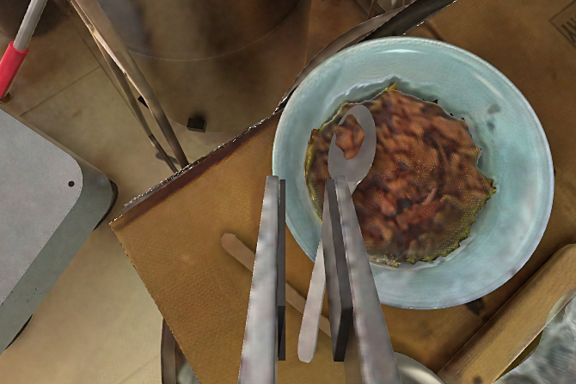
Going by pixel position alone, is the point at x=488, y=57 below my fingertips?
No.
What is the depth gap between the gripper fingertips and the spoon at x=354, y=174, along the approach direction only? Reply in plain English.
Still 102 mm.
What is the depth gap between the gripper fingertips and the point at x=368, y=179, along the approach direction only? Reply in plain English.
Still 106 mm.
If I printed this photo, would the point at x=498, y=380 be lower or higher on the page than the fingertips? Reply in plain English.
In the photo, the point at x=498, y=380 appears lower than the fingertips.
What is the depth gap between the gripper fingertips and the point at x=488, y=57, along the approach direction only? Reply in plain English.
Still 199 mm.
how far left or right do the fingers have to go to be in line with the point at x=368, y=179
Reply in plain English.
50 mm to the right, roughly.
